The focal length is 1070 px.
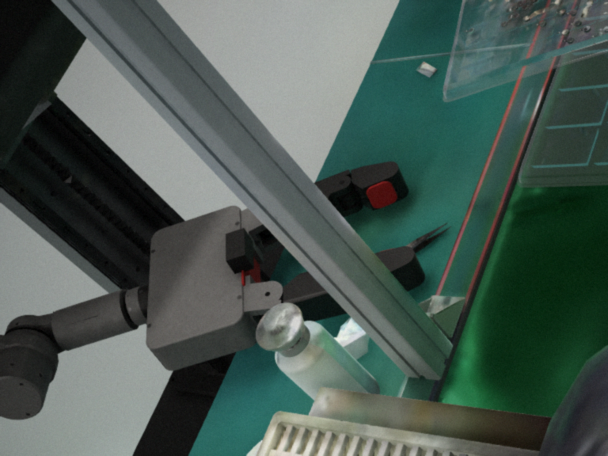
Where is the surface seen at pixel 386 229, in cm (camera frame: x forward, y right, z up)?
(119.3, 9.2, -0.1)

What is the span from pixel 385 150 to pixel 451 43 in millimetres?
169

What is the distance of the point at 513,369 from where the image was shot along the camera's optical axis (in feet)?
3.253

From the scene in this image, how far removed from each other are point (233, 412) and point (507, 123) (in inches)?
17.06

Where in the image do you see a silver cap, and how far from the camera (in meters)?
[285, 334], 0.965 meters

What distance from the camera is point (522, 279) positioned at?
1.048 m

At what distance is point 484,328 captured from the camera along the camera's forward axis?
1038mm

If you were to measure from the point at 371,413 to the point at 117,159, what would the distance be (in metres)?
0.636

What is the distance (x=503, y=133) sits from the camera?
1.170m

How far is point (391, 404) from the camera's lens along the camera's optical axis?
0.912 m

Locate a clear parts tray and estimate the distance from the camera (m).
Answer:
[495,43], 1.266 m

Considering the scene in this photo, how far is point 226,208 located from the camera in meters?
1.227

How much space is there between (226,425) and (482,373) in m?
0.297

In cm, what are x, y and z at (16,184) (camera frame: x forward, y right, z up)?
(129.7, -34.8, 5.3)

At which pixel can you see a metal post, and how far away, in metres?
[145, 64], 0.736 metres

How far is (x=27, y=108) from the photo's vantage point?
3.300 feet

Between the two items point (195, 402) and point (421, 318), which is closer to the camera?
point (421, 318)

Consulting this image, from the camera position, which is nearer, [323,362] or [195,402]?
[323,362]

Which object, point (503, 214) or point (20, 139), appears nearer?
point (503, 214)

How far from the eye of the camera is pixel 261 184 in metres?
0.821
